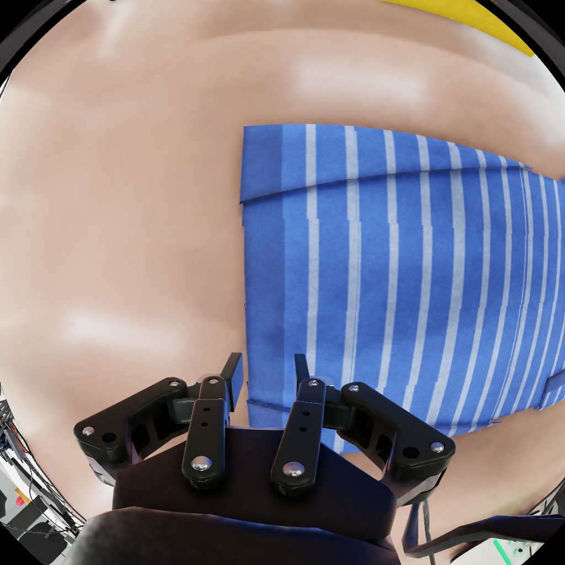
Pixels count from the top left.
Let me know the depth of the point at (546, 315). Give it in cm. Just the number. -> 14.6
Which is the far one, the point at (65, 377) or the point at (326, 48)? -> point at (65, 377)
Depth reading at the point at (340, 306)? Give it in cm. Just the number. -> 16.5
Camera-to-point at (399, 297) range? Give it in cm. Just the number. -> 16.0
